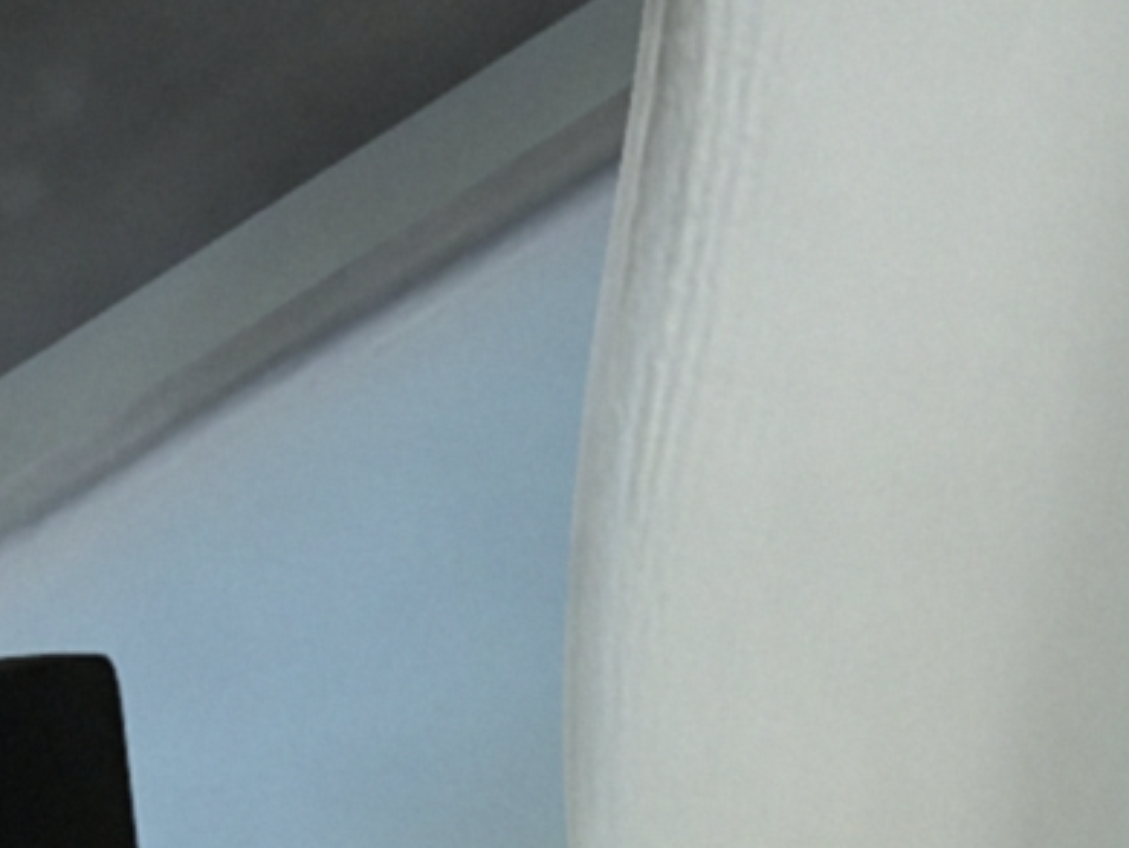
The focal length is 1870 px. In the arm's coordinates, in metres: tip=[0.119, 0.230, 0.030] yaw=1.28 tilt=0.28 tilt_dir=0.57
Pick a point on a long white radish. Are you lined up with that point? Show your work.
Long white radish: pixel (1055, 224)
Spot straight below the gripper: (491, 220)
Error right in the image ≈ 0.023 m
Error up in the image ≈ 0.014 m
Image right, in the arm's axes = (cos(yaw), sin(yaw)) = (cos(1.28), sin(1.28)) = (0.287, 0.958)
Image up, in the arm's axes = (-sin(yaw), cos(yaw)) = (-0.958, 0.287)
Move = error right × image right + error up × image up = 0.023 × (0.287, 0.958) + 0.014 × (-0.958, 0.287) = (-0.007, 0.026) m
Target = tip + move = (0.119, 0.230) + (-0.007, 0.026) = (0.112, 0.256) m
Distance to move = √((-0.007)² + 0.026²) = 0.027 m
Lined up (within 0.02 m)? 0.027 ≥ 0.02, so no
